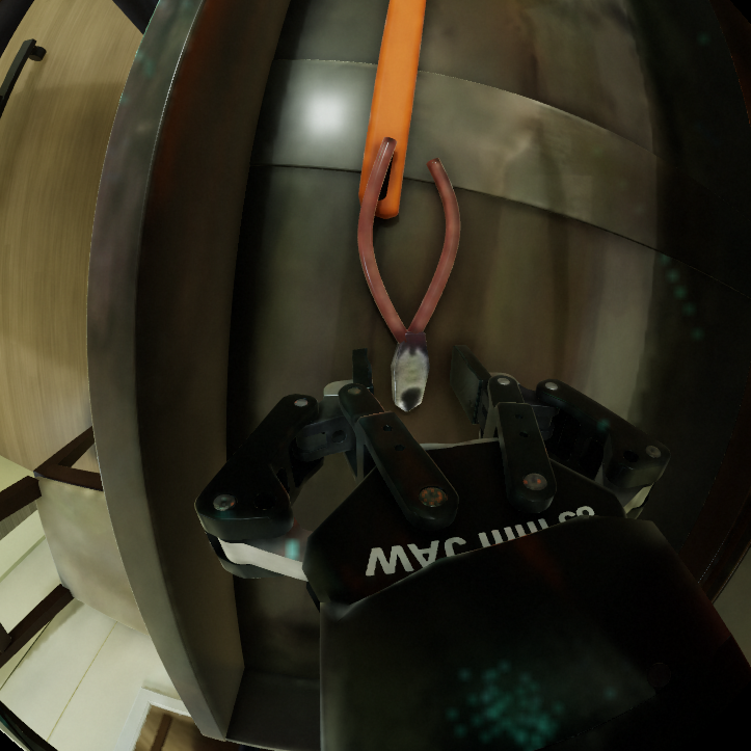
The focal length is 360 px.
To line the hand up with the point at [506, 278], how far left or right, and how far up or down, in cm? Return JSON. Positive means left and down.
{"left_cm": -5.1, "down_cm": -4.2}

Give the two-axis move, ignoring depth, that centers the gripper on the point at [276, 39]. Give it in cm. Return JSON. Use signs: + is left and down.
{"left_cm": 6.8, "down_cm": -17.6}

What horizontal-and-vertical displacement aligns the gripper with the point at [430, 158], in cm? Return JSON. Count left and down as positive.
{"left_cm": -1.2, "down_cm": -10.0}

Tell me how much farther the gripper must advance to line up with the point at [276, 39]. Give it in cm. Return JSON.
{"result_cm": 4.6}

